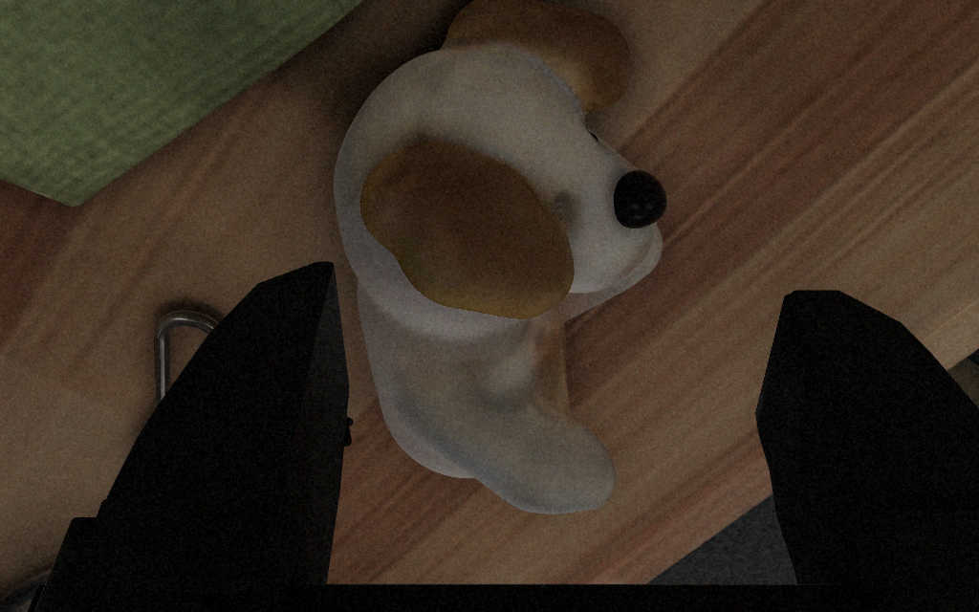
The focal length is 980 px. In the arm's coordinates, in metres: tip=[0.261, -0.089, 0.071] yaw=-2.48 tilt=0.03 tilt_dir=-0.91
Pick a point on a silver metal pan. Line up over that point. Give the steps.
Silver metal pan: pixel (159, 331)
Where the gripper would land: (548, 297)
Offset right in the image: about -0.064 m
Offset up in the image: about -0.026 m
Image right, in the arm's axes = (cos(yaw), sin(yaw)) = (cos(-2.48), sin(-2.48)) = (-0.789, -0.614)
Image up, in the arm's axes = (-sin(yaw), cos(yaw)) = (0.614, -0.789)
Move = offset right * image right + offset up * image up = -0.064 * (-0.789, -0.614) + (-0.026) * (0.614, -0.789) = (0.035, 0.060) m
New position = tip + move = (0.261, -0.089) + (0.035, 0.060) = (0.296, -0.029) m
Distance to move = sqrt(0.035^2 + 0.060^2) = 0.069 m
Lined up to begin with (within 0.02 m)? 0.069 >= 0.02, so no
